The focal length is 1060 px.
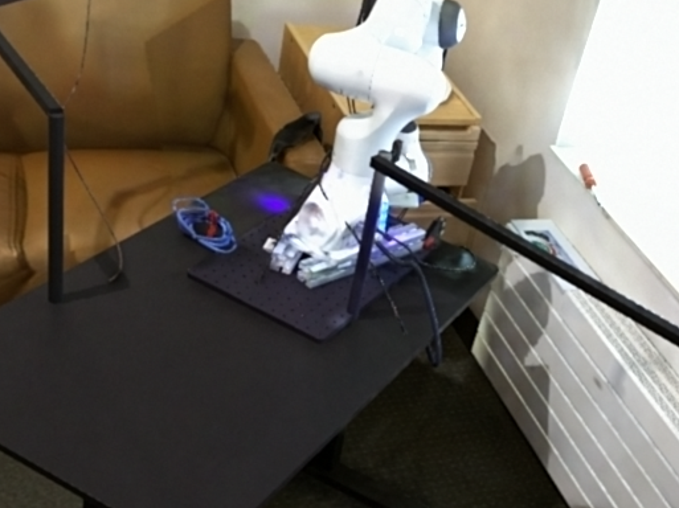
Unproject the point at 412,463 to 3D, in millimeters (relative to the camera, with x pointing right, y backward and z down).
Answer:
(192, -2788, 554)

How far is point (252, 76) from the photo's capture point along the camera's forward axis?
2938 mm

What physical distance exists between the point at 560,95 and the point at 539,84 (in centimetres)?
11.2

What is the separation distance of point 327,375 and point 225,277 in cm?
31.1

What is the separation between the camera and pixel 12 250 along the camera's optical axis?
2544 mm

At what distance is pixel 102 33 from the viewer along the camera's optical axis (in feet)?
9.491

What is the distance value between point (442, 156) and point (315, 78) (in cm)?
93.7

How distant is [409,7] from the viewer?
2095 millimetres

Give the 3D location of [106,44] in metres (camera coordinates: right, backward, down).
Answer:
(-0.585, -2.902, -0.535)

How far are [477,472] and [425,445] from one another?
0.162 m

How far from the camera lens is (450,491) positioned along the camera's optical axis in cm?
272.1

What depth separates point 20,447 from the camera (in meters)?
1.645

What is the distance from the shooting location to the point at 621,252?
2.468m

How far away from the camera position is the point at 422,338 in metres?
2.018

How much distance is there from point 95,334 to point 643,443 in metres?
1.136

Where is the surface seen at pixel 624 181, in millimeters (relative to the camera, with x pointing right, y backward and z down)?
(719, -2635, -186)

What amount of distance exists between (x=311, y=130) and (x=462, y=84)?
0.716 metres

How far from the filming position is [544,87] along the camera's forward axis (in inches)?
109.09
